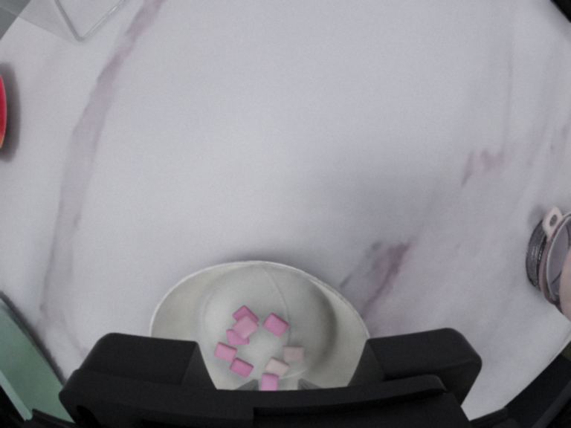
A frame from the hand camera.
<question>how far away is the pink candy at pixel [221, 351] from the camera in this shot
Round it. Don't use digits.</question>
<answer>Eighteen centimetres</answer>
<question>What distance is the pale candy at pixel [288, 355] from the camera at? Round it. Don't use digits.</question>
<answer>Eighteen centimetres</answer>
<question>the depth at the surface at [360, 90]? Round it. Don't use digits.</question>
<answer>Seventeen centimetres</answer>
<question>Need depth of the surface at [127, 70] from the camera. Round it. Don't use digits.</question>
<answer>Seventeen centimetres</answer>
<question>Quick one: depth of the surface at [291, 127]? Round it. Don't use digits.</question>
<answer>Seventeen centimetres</answer>
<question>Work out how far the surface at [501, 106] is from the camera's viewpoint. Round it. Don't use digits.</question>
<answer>Sixteen centimetres</answer>
